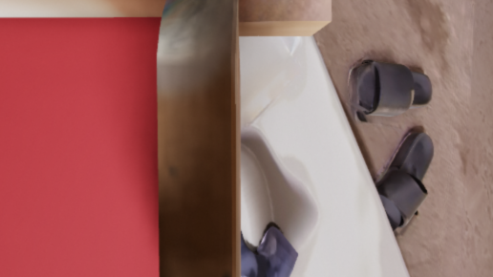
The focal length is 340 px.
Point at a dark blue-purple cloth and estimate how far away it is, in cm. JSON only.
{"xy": [278, 253], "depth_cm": 52.7}
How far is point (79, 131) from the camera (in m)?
0.198
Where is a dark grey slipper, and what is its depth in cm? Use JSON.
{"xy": [390, 92], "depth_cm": 71.0}
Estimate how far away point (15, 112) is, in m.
0.200
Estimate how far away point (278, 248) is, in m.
0.528
